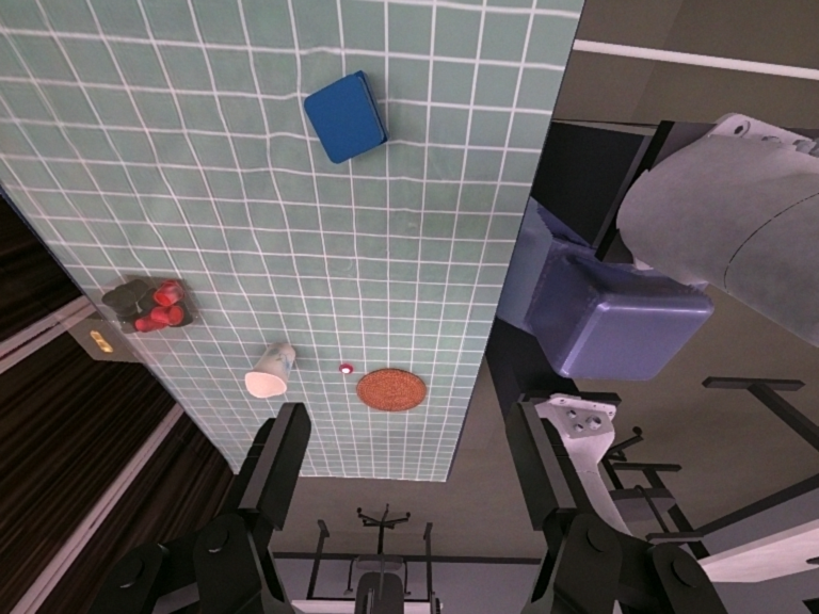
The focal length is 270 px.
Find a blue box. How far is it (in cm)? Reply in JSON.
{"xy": [333, 117], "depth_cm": 26.2}
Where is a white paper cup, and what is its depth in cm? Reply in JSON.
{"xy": [271, 365], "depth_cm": 47.5}
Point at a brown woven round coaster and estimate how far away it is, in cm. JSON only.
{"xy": [399, 396], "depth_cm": 61.7}
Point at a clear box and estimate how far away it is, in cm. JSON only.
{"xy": [155, 322], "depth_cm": 39.4}
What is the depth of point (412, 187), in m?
0.354
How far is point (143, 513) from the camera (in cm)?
89.2
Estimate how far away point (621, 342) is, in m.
0.479
